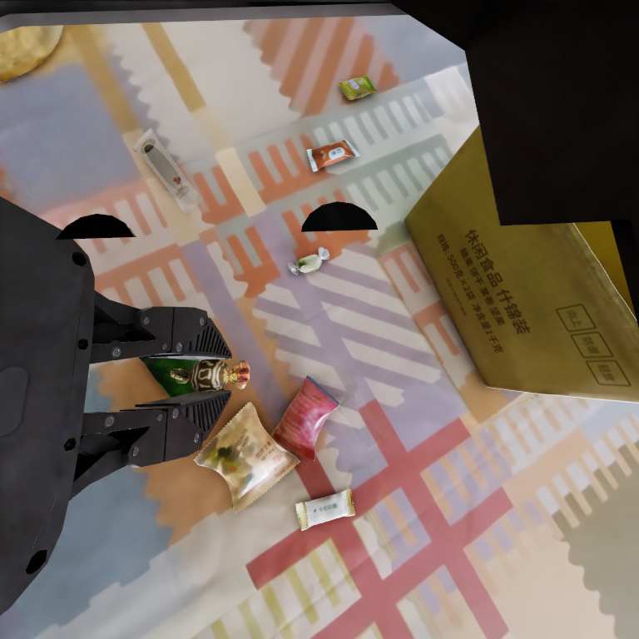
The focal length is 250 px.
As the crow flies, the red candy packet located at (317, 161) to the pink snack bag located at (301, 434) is 323 mm.
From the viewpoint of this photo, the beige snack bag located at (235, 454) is 228 mm away.
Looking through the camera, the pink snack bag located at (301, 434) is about 236 mm away.
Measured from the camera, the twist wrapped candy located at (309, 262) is 289 mm away.
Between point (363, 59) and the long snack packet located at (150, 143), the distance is 329 mm.
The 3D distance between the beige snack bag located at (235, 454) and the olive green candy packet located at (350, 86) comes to 479 mm.
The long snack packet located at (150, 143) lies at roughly 290 mm from the camera.
